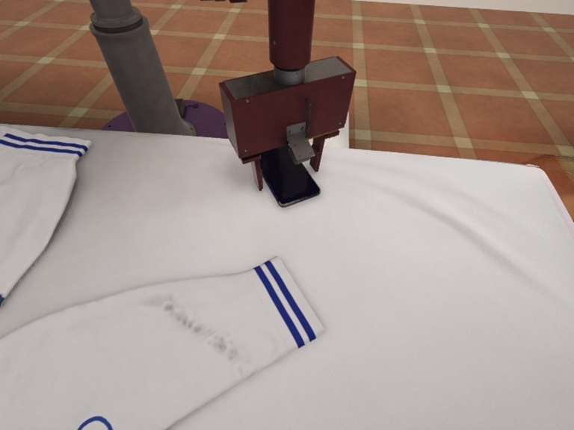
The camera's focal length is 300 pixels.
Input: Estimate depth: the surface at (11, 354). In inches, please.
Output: 12.5 inches
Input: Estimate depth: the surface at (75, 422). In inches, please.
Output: 11.2 inches
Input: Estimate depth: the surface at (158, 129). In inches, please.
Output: 41.7 inches
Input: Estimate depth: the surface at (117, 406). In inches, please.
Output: 11.4 inches
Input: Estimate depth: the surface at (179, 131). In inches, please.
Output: 44.3 inches
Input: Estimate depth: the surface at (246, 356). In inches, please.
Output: 12.7 inches
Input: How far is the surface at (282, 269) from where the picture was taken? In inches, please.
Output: 15.2 inches
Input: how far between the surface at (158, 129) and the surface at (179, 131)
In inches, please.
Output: 3.4 inches
